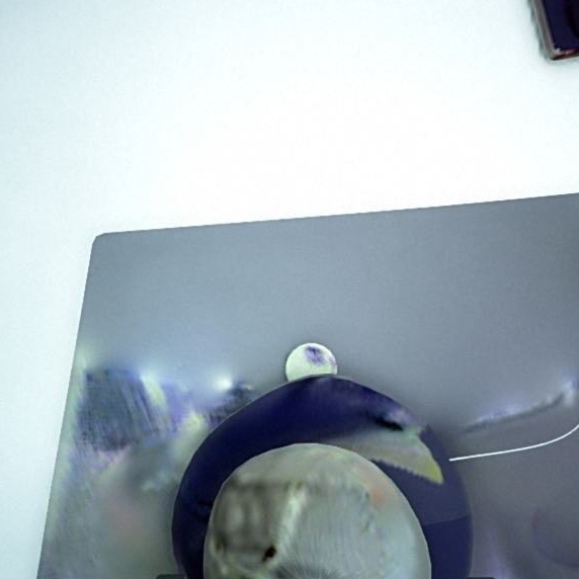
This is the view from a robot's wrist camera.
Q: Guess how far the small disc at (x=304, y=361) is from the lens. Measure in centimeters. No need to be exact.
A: That's 27 cm.
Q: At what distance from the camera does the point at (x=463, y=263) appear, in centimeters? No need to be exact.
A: Estimated at 28 cm.
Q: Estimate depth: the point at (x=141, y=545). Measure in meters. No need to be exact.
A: Its depth is about 0.26 m.
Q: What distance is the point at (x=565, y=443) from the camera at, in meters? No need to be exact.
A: Maybe 0.26 m.
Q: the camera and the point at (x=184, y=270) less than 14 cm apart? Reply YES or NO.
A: NO.
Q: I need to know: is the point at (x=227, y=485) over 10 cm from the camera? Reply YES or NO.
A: YES.
